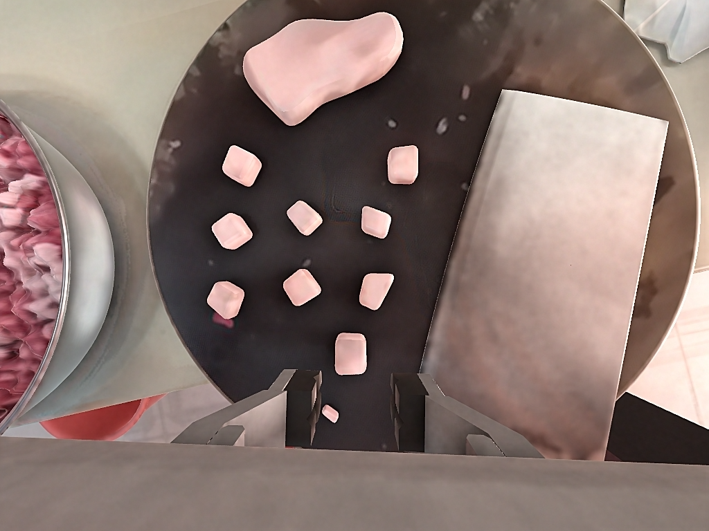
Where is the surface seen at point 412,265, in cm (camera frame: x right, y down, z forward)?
(3.3, 0.0, 11.7)

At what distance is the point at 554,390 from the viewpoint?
110 mm

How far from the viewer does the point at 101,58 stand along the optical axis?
0.17 meters

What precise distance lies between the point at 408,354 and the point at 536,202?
0.11 meters

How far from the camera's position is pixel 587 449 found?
0.356 ft

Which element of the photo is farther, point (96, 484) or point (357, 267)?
point (357, 267)

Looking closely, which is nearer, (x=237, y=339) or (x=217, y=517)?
(x=217, y=517)

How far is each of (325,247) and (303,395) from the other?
0.07m

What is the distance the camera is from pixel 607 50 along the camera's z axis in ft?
0.38

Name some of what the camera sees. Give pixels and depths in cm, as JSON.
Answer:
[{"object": "pink rounded block", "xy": [352, 352], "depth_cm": 10.6}]

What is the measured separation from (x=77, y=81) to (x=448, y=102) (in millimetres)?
289

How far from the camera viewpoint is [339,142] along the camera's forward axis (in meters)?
0.12

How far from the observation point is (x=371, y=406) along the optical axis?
115 mm

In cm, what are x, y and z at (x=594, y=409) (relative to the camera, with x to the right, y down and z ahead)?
(12.7, 7.7, 10.9)

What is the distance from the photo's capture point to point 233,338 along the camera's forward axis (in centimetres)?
11.9

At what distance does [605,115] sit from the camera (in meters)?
0.11

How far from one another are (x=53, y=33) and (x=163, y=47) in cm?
9.5
